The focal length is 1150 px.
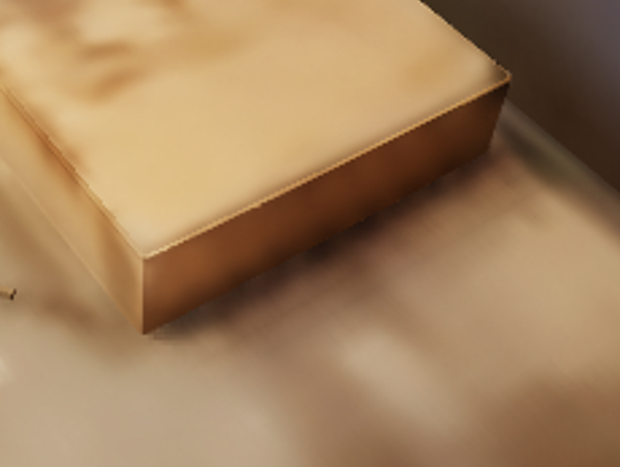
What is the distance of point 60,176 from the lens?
0.150m

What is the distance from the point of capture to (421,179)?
17.2 centimetres

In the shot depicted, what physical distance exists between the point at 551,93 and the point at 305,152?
0.050m

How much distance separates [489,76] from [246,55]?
0.036 meters

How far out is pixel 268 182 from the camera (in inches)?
5.87

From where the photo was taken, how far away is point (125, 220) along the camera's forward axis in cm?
14.2

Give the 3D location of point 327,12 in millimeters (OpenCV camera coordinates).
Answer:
(3, -33, 174)

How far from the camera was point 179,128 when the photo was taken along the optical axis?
15.3 centimetres

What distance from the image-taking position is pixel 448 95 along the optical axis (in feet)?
0.541

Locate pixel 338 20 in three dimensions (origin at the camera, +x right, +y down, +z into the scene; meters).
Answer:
(0.004, -0.032, 0.173)

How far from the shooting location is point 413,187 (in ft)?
0.565

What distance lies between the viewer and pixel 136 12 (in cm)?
16.7

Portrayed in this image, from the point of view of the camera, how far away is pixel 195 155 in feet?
0.494

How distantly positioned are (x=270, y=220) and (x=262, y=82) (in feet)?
0.073

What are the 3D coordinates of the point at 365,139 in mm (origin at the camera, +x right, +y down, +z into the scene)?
(8, -13, 157)
